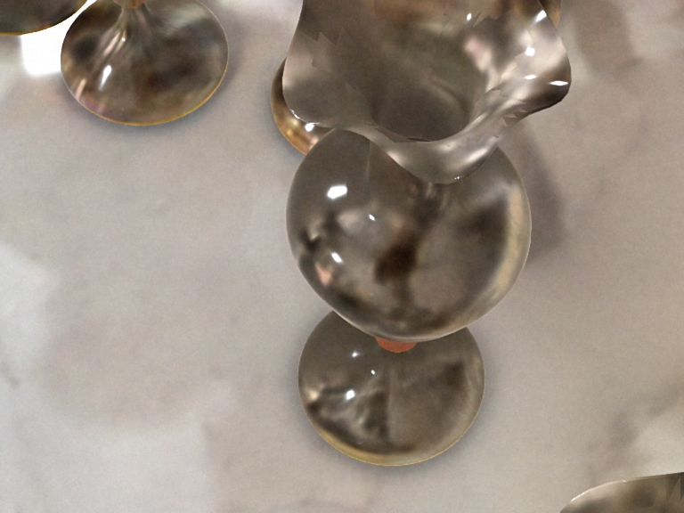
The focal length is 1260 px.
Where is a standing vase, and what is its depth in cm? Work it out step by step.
Position in the image: (425, 97)
Edges: (286, 232), (530, 232)
Size in pixels = 530 - 286 = 244 px
True size ≈ 8.4 cm
Depth = focal length × true size / size in pixels = 1260 × 8.4 / 244 = 43.4 cm
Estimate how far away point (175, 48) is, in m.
0.621
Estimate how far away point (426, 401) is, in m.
0.547
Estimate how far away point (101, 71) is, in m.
0.617
